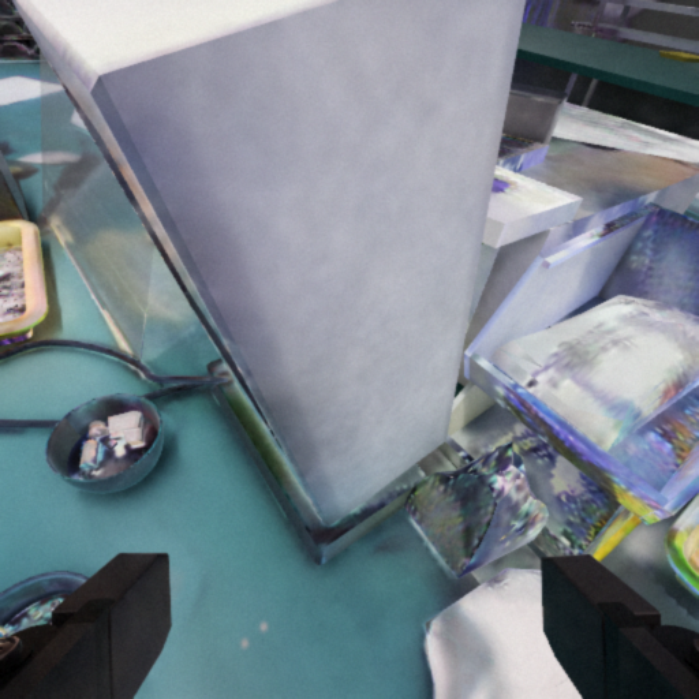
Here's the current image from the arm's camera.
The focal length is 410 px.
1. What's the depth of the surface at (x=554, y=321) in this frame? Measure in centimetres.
30.2 cm
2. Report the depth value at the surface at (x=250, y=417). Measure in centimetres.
26.6 cm
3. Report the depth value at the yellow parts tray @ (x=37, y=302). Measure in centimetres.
32.6 cm
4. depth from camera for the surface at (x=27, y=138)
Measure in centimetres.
62.9 cm
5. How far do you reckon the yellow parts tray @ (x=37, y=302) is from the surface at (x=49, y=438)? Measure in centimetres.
14.6 cm
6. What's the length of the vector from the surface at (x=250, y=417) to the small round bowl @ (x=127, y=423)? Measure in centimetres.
7.8 cm
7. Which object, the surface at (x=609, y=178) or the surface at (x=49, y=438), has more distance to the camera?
the surface at (x=609, y=178)
